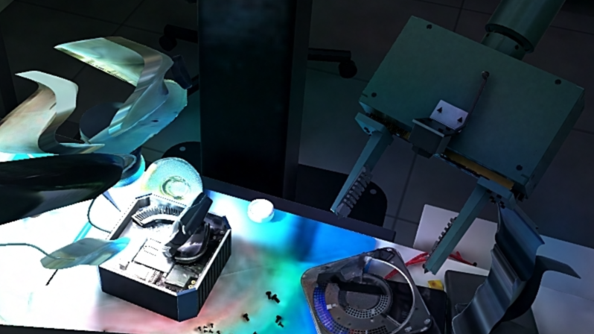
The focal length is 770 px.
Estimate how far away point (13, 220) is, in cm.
60.8
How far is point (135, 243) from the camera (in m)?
0.871
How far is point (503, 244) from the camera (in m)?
0.719
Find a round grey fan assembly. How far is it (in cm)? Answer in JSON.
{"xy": [362, 293], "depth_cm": 83.1}
